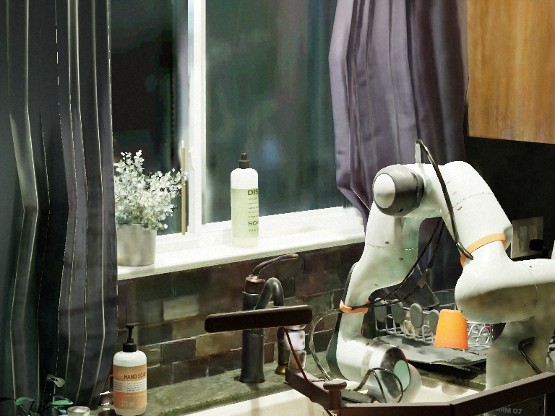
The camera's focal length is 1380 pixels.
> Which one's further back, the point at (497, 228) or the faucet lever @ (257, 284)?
faucet lever @ (257, 284)
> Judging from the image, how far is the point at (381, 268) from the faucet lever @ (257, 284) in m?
0.30
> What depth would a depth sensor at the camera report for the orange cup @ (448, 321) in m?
3.06
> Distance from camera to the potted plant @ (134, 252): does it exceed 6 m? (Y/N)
N
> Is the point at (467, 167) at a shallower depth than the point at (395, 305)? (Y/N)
Y
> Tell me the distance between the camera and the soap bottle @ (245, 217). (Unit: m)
3.13
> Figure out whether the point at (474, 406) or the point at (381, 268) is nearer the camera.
point at (474, 406)
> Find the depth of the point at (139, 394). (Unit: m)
2.77
